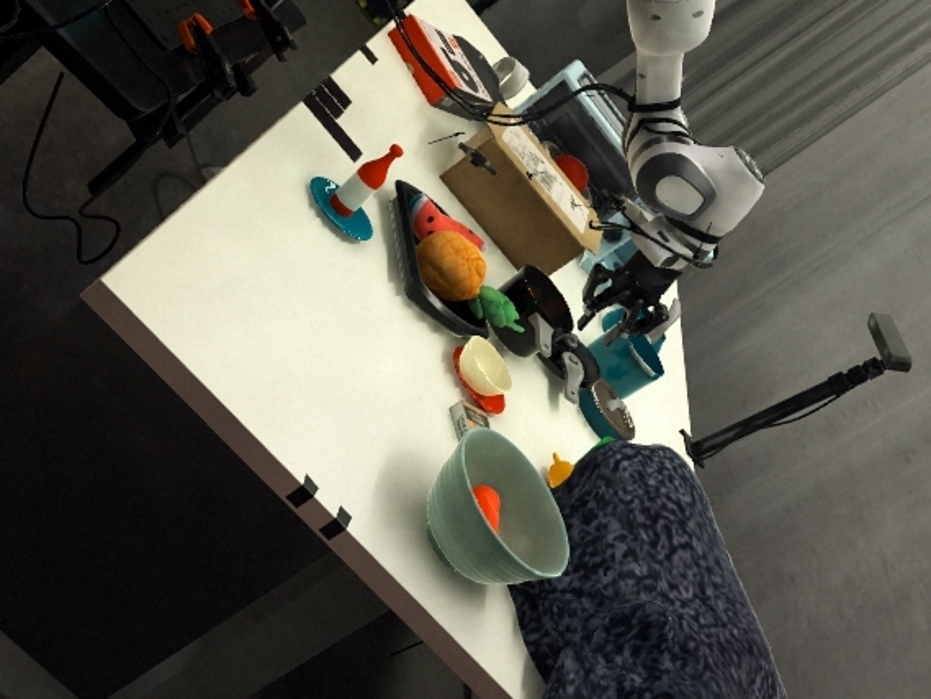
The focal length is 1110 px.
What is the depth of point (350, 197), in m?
1.326
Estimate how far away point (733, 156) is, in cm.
149.0
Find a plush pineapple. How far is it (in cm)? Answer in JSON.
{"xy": [444, 275], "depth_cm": 140.8}
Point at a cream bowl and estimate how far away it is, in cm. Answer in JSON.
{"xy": [480, 364], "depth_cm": 140.7}
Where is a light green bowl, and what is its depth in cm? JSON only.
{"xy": [462, 536], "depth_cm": 103.6}
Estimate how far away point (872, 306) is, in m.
2.501
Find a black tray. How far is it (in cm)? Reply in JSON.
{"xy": [452, 323], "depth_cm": 140.6}
